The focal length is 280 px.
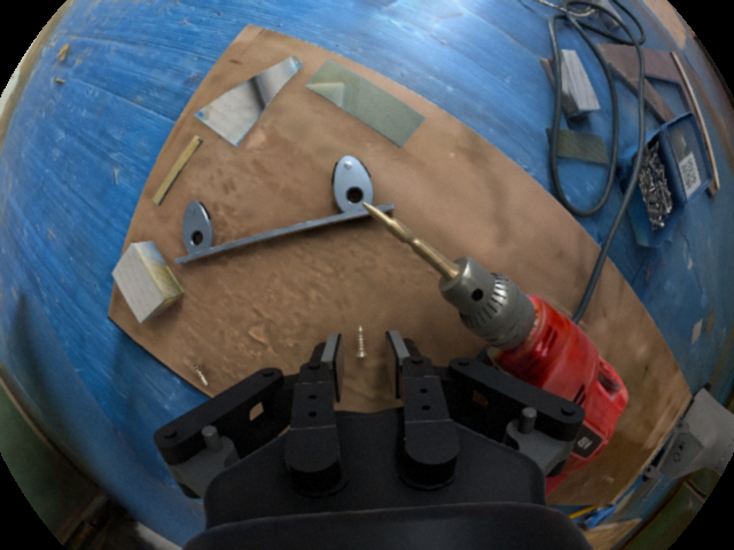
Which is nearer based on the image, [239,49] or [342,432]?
[342,432]

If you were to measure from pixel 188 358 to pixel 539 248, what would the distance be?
24.8cm

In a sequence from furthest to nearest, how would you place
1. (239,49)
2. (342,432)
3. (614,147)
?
1. (614,147)
2. (239,49)
3. (342,432)

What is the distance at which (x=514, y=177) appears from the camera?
0.495ft

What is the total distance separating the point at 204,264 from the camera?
15.2 cm

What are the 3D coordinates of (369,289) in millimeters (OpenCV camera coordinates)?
(2, 8, 159)

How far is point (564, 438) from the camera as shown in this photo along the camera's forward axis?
5.8 centimetres

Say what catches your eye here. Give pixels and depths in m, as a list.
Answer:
- dark grey cord (559,187): 0.169 m
- blue screw box (640,220): 0.168 m
- grey metal bracket (351,174): 0.143 m
- red electric drill (567,369): 0.108 m
- flat trapezoid (233,103): 0.135 m
- grey-green rectangular slab (397,118): 0.142 m

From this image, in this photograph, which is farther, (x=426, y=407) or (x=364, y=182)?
(x=364, y=182)

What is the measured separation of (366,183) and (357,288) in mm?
58

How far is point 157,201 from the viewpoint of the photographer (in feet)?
0.465

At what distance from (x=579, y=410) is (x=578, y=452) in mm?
118

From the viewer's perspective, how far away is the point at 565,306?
0.167 metres

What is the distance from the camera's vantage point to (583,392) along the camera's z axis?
0.357ft

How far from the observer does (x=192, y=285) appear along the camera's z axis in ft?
0.505

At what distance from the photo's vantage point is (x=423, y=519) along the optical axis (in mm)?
21

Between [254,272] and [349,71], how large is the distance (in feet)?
0.434

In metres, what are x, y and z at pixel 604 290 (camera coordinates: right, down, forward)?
(0.189, 0.012, 0.167)
